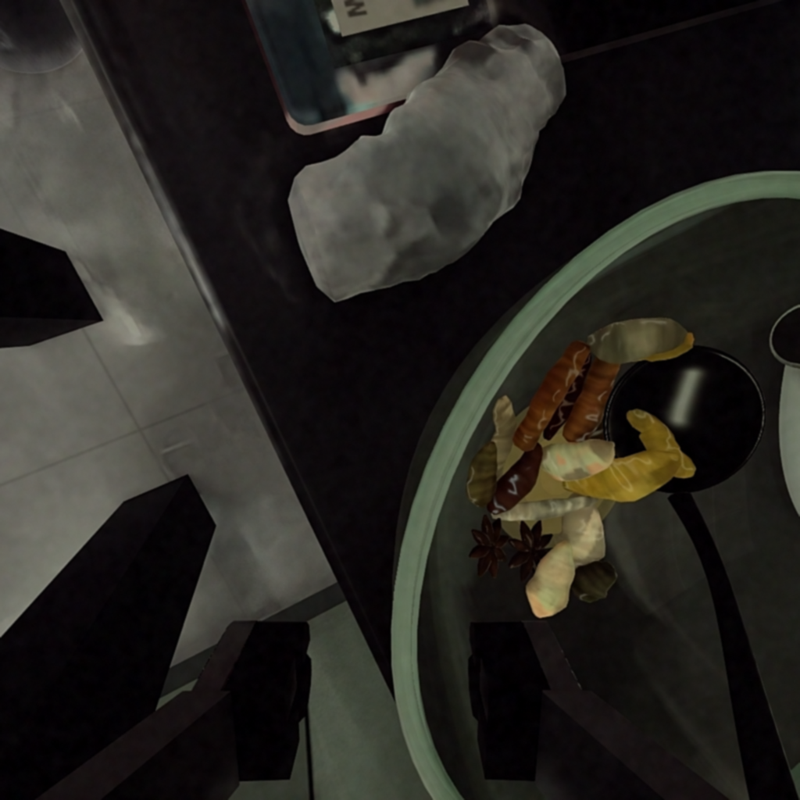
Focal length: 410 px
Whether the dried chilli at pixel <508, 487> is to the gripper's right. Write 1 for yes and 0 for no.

1

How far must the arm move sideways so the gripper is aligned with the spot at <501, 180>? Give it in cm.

3.5 cm right

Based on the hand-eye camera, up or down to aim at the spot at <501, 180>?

up

